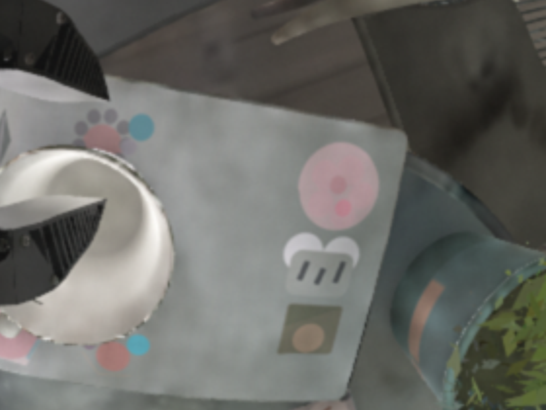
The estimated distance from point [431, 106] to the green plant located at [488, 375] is 45.7 cm.
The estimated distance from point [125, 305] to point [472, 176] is 63.1 cm.
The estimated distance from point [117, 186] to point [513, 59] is 66.4 cm.
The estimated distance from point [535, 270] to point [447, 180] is 11.7 cm.
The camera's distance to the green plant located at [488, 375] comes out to 30.2 cm.
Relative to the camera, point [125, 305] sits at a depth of 22.1 cm.
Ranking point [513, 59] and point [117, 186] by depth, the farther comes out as point [513, 59].
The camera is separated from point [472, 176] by 71.2 cm.
